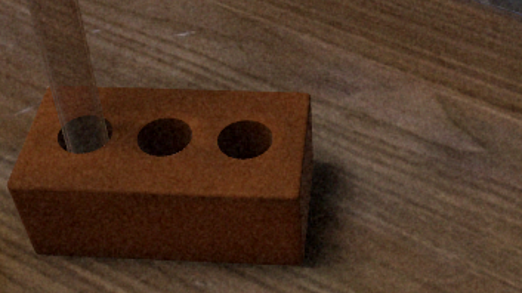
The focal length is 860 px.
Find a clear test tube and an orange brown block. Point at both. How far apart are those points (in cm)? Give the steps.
Clear test tube: pixel (76, 91), depth ≈ 28.9 cm
Orange brown block: pixel (243, 206), depth ≈ 28.9 cm
Offset across the image ≈ 6.8 cm
Depth offset = 28.9 − 28.9 = 0.0 cm
Distance = √(offset across the image² + depth offset²) = √(6.8² + 0.0²) = 6.8 cm
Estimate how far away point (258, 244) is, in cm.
30.4
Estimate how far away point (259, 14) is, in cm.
41.5
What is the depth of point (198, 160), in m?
0.297
